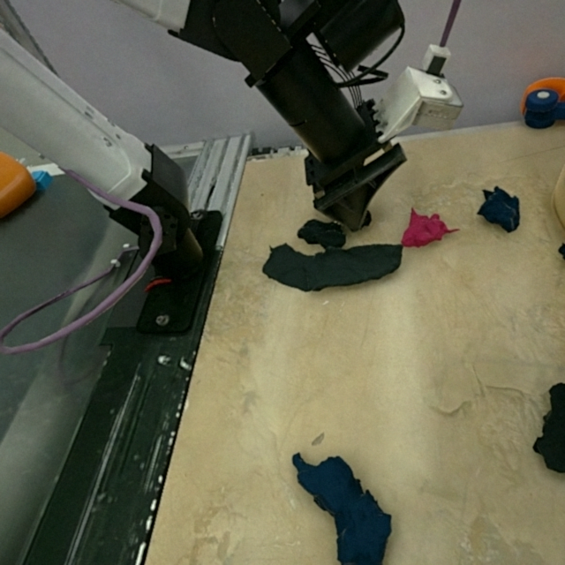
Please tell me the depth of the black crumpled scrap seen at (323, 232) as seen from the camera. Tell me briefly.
45.3 centimeters from the camera.

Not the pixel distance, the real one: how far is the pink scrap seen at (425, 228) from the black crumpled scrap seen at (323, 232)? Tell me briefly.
Somewhere around 11.9 centimeters.

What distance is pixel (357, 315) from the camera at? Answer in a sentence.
It's 39.5 centimeters away.

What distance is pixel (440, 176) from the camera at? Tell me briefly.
Roughly 49.2 centimeters from the viewpoint.

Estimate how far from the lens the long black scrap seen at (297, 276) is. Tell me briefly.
Around 44.2 centimeters.

